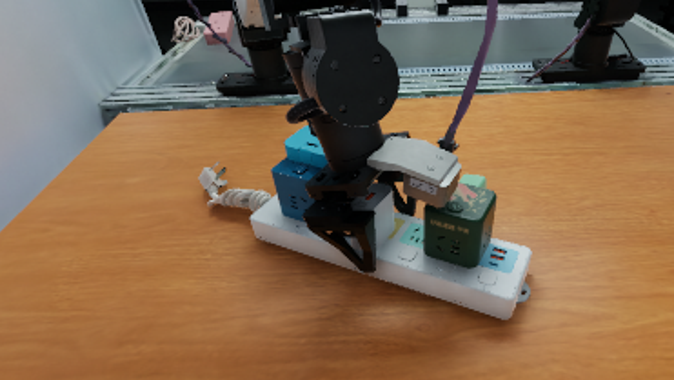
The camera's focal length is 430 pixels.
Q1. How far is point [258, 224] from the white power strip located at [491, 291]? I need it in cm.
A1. 26.4 centimeters

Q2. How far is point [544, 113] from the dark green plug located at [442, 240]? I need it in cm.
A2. 43.6 centimeters

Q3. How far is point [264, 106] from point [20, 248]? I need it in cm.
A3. 42.1 centimeters

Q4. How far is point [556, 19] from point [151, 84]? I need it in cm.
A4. 101.4 centimeters

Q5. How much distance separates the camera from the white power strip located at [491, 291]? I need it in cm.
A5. 36.1 centimeters

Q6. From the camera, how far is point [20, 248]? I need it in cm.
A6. 55.8 centimeters

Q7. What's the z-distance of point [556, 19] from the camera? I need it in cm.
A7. 114.7 centimeters

